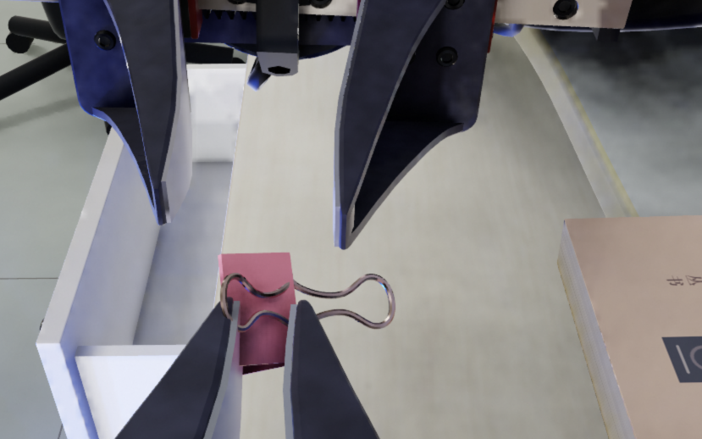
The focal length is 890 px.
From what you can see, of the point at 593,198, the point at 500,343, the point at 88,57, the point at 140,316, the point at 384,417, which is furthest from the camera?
the point at 140,316

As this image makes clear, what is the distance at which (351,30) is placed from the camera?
227 mm

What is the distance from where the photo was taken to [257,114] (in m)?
0.454

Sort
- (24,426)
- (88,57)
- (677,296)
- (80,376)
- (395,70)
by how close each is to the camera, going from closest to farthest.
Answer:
(395,70) < (88,57) < (677,296) < (80,376) < (24,426)

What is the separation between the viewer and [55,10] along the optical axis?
152.6 centimetres

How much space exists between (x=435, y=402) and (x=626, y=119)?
131mm

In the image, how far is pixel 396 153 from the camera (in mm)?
199

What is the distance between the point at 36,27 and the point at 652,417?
193.2cm

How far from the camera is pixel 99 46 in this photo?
0.211 meters

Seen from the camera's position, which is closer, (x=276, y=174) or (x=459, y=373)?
(x=459, y=373)

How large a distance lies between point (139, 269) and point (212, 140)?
19.5cm

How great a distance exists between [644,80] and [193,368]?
30.7 cm

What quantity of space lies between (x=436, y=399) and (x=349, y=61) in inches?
6.76

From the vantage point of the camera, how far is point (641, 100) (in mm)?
353

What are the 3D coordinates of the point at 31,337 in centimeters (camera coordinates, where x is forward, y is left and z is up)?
(135.0, 48.7, -18.0)

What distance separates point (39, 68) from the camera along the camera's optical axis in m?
1.782

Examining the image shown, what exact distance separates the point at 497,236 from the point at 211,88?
20.69 inches

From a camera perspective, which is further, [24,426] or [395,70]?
[24,426]

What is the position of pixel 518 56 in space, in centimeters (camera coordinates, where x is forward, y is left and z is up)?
(49.8, -9.4, 9.1)

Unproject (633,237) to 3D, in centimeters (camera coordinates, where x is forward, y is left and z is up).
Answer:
(26.2, -8.3, -0.5)

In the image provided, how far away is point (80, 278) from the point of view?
57.6 cm

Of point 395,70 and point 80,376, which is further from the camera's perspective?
point 80,376

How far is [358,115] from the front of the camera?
0.163 metres
